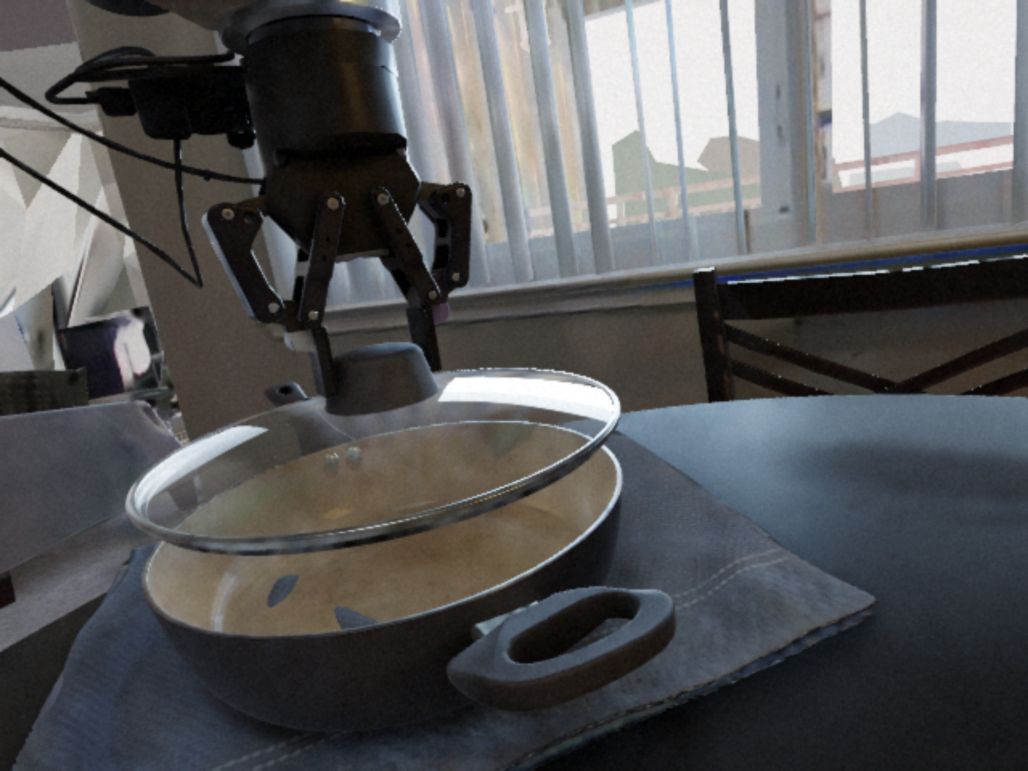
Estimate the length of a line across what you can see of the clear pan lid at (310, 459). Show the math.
Actual span ~ 25.8 cm
Opposite edges: (125, 506), (605, 386)
Span in the image = sqrt((605 - 125)**2 + (506 - 386)**2) = 495 px
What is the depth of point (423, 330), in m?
0.350
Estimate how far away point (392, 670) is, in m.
0.244
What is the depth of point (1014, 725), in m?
0.242
